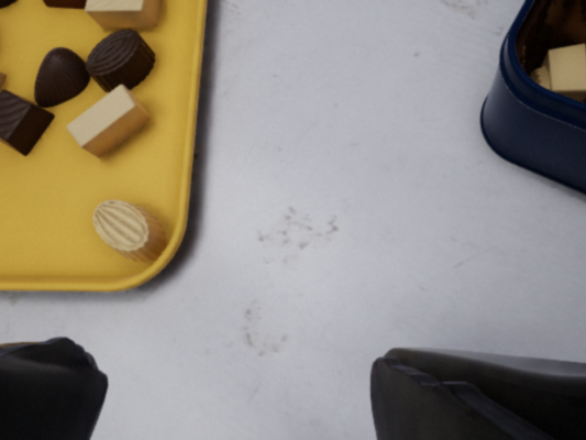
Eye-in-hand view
In this photo, does the dark rounded chocolate at [59, 77] lie less than 10 cm from the point the shot was taken from? Write 1 for yes and 0 for no.
=> 0
Which sits closer to the camera, pixel [50, 389] or the white rectangular chocolate at [91, 130], in this frame?
=> pixel [50, 389]
Is the dark blue box at [575, 151] located more distant from the camera compared to pixel [408, 92]? Write 1 for yes and 0 for no.
=> 0
Who is nearer to the camera, pixel [461, 222] or the dark square chocolate at [11, 120]?
=> pixel [461, 222]
Work out how far the white rectangular chocolate at [91, 130] is from the dark oval chocolate at [117, 58]. In cm, please. Number only.
=> 4.0
i need the depth for the dark oval chocolate at [117, 58]
In cm, please. Number only.
=> 26.2
What is the distance between the camera and pixel [396, 105], in cm? Number only.
=> 24.9
